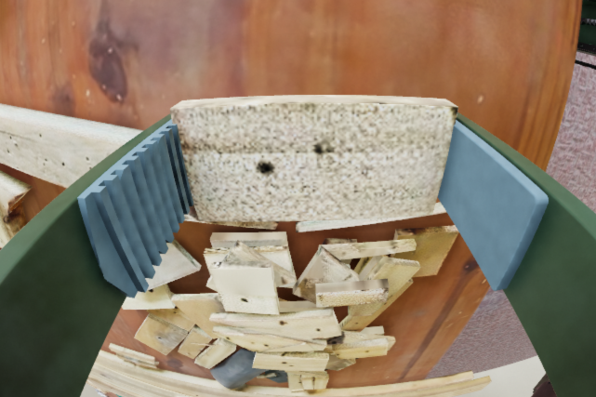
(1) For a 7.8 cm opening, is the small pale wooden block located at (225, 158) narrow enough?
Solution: Yes
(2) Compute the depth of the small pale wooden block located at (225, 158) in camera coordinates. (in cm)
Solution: About 7.2 cm
